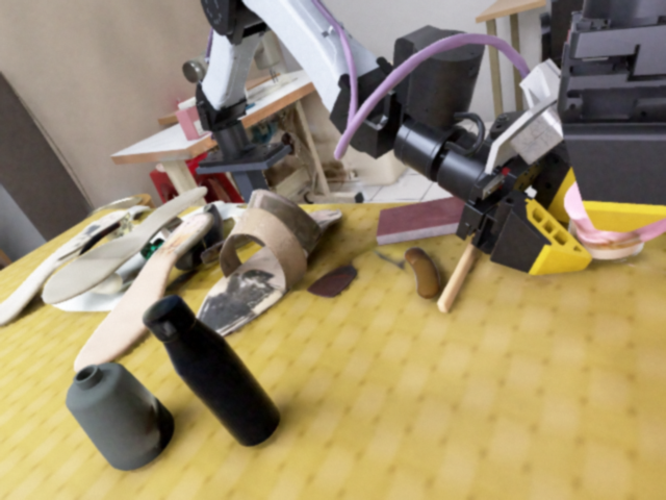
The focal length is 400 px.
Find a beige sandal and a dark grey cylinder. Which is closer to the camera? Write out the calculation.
Beige sandal: pixel (240, 301), depth ≈ 40.7 cm
Dark grey cylinder: pixel (117, 409), depth ≈ 26.5 cm
Comparison: 26.5 < 40.7
Answer: dark grey cylinder
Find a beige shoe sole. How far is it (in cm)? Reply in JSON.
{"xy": [120, 223], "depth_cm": 61.2}
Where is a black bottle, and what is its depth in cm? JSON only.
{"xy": [224, 373], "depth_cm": 23.9}
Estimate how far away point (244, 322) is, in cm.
38.1
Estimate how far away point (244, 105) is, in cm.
75.6
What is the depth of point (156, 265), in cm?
47.4
